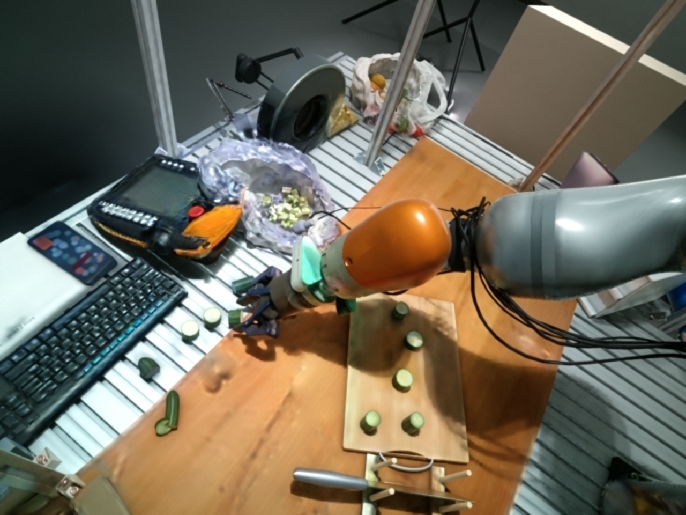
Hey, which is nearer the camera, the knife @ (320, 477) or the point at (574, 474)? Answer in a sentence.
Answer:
That's the knife @ (320, 477).
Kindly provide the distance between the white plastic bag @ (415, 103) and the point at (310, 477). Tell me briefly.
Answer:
roughly 1.080 metres
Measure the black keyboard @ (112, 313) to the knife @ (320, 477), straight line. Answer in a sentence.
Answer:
The distance is about 0.468 metres.
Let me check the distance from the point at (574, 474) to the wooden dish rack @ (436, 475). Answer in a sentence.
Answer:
It's about 0.293 metres.
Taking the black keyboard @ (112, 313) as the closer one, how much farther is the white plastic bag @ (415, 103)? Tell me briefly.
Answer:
Close to 0.532 metres.
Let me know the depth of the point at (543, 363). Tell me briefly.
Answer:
Depth: 0.912 metres.
